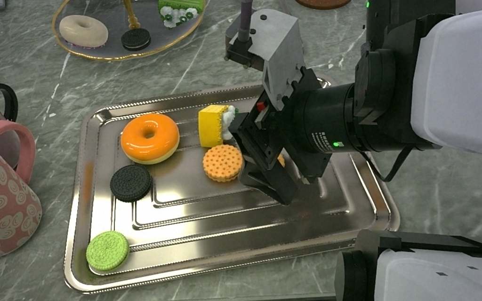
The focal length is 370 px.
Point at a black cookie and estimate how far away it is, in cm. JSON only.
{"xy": [132, 178], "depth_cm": 41.9}
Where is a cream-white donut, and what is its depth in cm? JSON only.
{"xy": [72, 25], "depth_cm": 55.4}
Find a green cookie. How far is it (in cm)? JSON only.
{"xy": [112, 242], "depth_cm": 37.4}
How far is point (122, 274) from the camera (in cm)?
36.5
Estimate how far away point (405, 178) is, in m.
0.42
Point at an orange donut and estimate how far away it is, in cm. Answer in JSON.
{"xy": [141, 133], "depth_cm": 44.6}
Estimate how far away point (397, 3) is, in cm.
24.7
